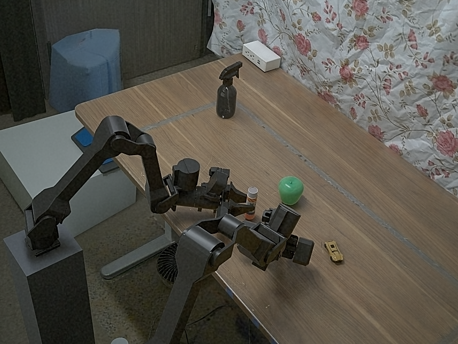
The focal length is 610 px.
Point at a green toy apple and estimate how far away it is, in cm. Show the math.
Pixel: (292, 185)
Edges: (291, 176), (291, 204)
Span in the image = 204 − 176 = 28 px
Physical span ≈ 7.8 cm
Depth = focal length × physical span / span in the image = 610 × 7.8 / 28 = 169.9 cm
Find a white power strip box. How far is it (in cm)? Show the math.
Pixel: (270, 60)
Edges: (244, 44), (276, 68)
Span in the image = √((276 − 244)² + (68 − 44)²) = 40 px
Physical span ≈ 15.3 cm
Depth = focal length × physical span / span in the image = 610 × 15.3 / 40 = 233.3 cm
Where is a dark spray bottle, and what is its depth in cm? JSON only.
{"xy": [223, 111], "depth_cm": 193.2}
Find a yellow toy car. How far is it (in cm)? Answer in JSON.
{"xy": [336, 258], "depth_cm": 153.9}
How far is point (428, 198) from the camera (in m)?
1.772
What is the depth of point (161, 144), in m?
1.828
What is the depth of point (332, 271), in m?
1.523
